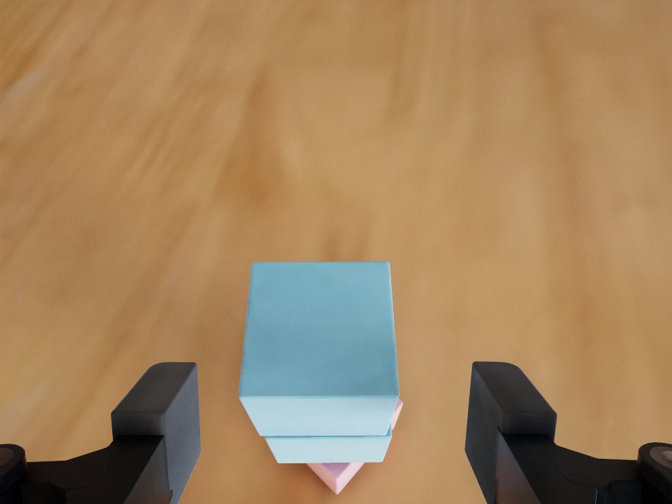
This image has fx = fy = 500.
<question>Which lies at the greater depth: the point at x=548, y=41 or the point at x=158, y=444?</question>
<answer>point at x=548, y=41</answer>
<question>Find the distance between the pink building block at x=336, y=481 and the camera. Answer in centimeters. No need to be exact.</question>
<answer>14</answer>
<question>Find the real distance, not the image one, between the point at x=348, y=263 and the pink building block at x=336, y=481. Answer in centimeters. No need to be exact.</question>
<answer>7</answer>
<question>Tell me how far it is between the point at x=548, y=41 and the point at x=542, y=122. Answer in centimeters. No need to be exact.</question>
<answer>7</answer>
<question>distance from the point at x=191, y=83 to the point at x=441, y=28? Answer in centimeters. No need to be exact.</question>
<answer>15</answer>
